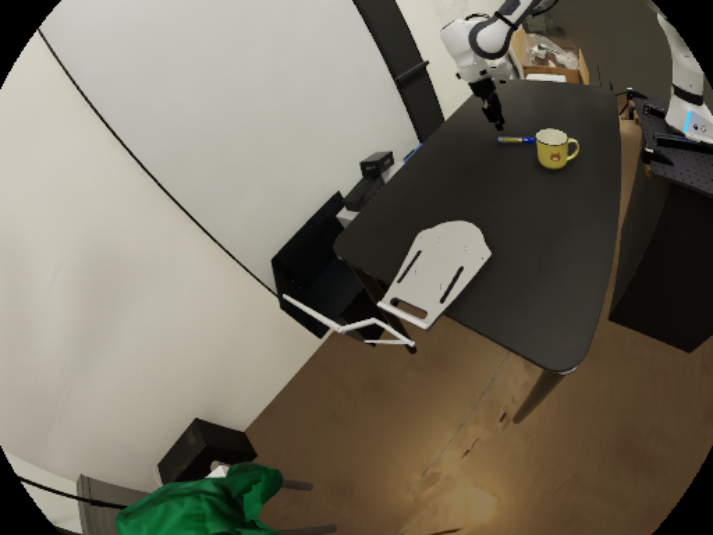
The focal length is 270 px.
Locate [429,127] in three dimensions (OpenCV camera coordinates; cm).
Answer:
(44.8, -85.7, 149.1)

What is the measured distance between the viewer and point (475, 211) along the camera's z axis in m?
0.63

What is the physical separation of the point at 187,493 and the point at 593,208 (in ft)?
4.01

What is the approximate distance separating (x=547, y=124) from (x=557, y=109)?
0.15m

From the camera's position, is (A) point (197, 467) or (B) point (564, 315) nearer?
(B) point (564, 315)

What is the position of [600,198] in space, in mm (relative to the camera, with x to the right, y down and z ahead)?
(589, -166, 461)

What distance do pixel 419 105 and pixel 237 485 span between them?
6.050ft

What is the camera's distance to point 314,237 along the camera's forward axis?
125.5 centimetres

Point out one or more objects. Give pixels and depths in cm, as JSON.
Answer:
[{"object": "yellow cup", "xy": [547, 146], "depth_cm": 53.4}, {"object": "white plate", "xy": [467, 255], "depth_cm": 54.4}]

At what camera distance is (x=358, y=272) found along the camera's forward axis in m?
0.84

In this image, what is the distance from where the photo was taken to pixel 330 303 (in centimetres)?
120.9

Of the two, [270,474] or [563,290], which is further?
[270,474]

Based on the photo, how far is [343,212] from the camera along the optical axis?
1.24 meters

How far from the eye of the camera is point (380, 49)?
1.08 metres

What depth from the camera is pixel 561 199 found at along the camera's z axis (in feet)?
1.70

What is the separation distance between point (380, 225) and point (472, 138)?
474mm

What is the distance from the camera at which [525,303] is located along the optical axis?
0.44 meters

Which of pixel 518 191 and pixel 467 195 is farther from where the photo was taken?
pixel 467 195
